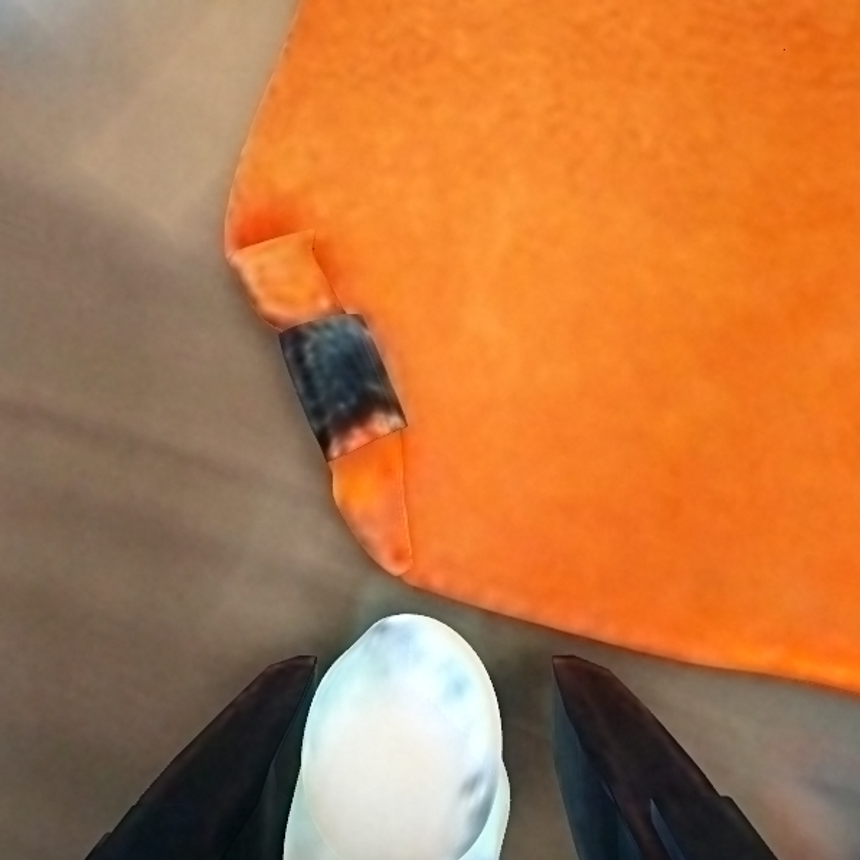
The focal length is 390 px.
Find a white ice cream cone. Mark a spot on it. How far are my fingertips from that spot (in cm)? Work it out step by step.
Where the fingertips would meet: pixel (433, 701), depth ≈ 9.0 cm
White ice cream cone: pixel (404, 741), depth ≈ 6.1 cm
Forward = object depth - fingertip depth = 6.1 - 9.0 = -2.9 cm
Right of the fingertips ≈ -0.4 cm
Down from the fingertips ≈ -1.9 cm
Total distance = √(forward² + right² + down²) = √((-2.9)² + (-0.4)² + (-1.9)²) = 3.5 cm
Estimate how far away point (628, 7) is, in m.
0.108
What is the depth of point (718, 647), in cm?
9.4
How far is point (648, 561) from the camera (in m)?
0.097
